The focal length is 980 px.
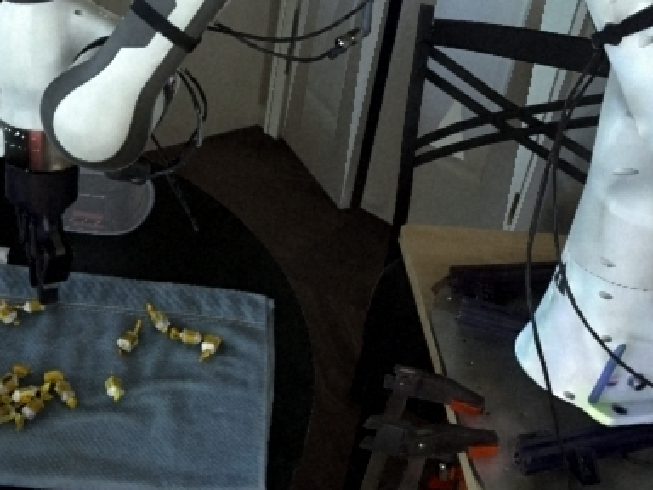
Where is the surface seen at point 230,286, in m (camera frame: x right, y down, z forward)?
(-0.120, 0.052, 1.219)

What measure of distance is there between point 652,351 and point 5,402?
0.646 metres

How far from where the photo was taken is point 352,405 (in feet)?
7.173

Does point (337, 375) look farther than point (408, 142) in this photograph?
Yes

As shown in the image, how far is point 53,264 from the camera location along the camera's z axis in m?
1.004

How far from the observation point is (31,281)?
109.8 cm

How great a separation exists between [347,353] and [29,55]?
1.537 m

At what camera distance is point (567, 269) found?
3.279 ft

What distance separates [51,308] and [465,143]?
0.975 metres

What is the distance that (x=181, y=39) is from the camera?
2.658 ft

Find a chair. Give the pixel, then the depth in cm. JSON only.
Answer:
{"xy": [400, 336], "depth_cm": 164.9}

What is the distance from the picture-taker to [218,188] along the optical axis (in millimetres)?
2876

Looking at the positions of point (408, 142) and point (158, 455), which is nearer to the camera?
point (158, 455)

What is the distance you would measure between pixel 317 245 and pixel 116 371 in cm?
167.3

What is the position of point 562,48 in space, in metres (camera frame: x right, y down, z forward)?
(0.421, -0.354, 1.792)

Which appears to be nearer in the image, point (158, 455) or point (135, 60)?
point (135, 60)

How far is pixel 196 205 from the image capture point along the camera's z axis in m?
1.367

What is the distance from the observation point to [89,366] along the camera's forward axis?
1048mm
